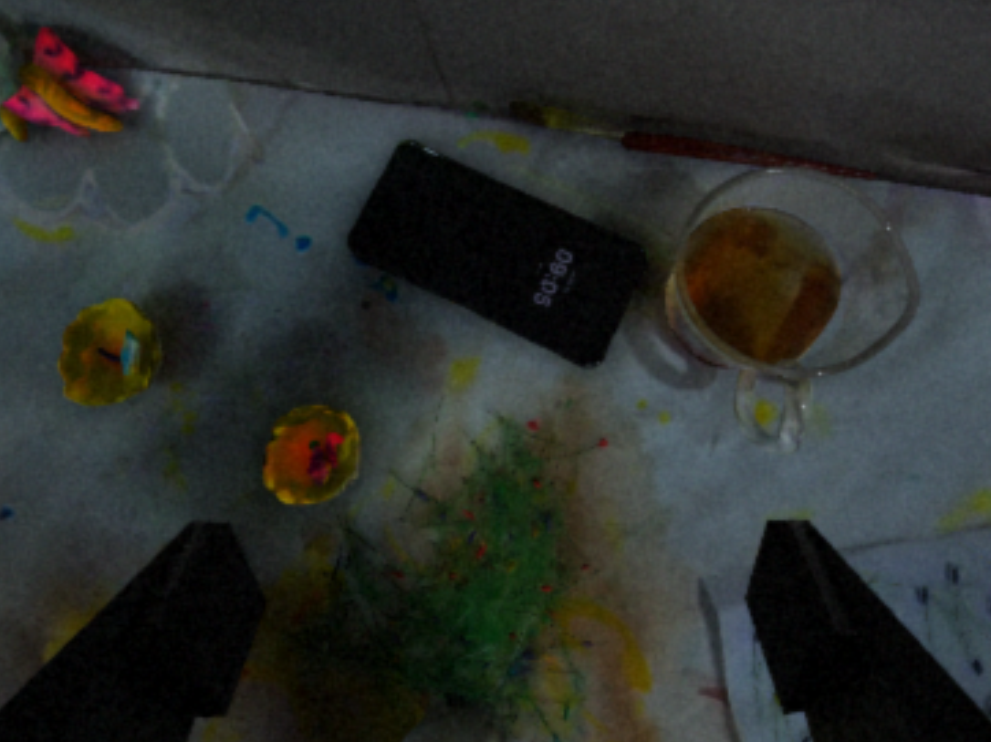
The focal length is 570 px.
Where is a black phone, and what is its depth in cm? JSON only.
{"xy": [581, 286], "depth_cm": 31.8}
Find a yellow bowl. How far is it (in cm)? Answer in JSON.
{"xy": [88, 373], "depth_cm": 33.0}
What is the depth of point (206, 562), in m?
0.092
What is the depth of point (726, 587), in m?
0.296
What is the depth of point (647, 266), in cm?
31.8
